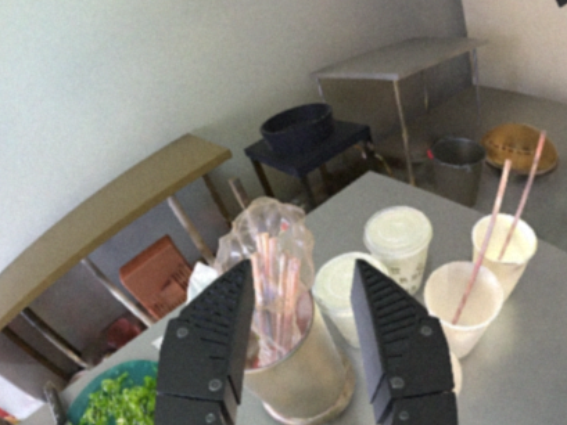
Q1. Report the point-to-point distance between the dark grey pail at 465,152 and the spot at 186,349. Give it in meters. Answer in a sentence.
A1. The distance separating the dark grey pail at 465,152 and the spot at 186,349 is roughly 1.829 m.

Q2. Could you tell me how far apart the spot at 412,317 and the spot at 293,166 really are? Give it in meters. Answer in a sentence.
A2. Taking depth into account, the spot at 412,317 and the spot at 293,166 are 1.146 m apart.

Q3. Need the closer of the spot at 442,291 and the spot at 374,72 to the camera. Answer in a sentence.
A3. Of the spot at 442,291 and the spot at 374,72, the shallower in depth is the spot at 442,291.

Q4. From the camera's viewpoint, is the dark grey pail at 465,152 closer in than the spot at 380,252? Yes or no?
A4. No.

Q5. Roughly how far is the spot at 380,252 from the spot at 374,72 in the actual scene? Give it in meters. Answer in a sentence.
A5. distance from the spot at 380,252 to the spot at 374,72 is roughly 1.361 m

